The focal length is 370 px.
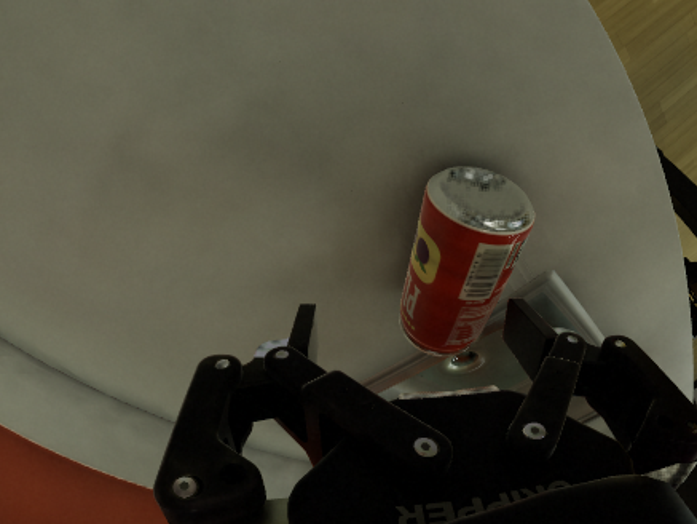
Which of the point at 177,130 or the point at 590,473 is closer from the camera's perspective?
the point at 590,473

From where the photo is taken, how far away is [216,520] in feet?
0.194

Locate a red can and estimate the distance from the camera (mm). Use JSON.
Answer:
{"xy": [445, 262], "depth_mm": 169}

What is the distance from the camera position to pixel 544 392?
0.263 ft

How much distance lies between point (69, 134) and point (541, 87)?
261 millimetres

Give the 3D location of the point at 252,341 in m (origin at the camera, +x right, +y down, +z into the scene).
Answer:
(-0.081, 0.067, 0.299)

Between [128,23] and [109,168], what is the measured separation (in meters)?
0.087

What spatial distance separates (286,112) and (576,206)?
0.612 feet

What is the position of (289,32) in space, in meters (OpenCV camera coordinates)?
(-0.026, -0.101, 0.139)

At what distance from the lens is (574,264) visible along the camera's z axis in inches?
9.55

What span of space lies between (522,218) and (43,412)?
53.2 cm

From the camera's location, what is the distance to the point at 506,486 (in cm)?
6.2

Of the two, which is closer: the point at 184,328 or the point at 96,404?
the point at 184,328

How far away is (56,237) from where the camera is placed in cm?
21.4

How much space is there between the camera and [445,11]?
0.132 meters

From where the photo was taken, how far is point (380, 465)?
0.071 meters

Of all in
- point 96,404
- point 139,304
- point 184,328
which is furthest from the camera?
point 96,404

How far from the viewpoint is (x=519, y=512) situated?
0.034m
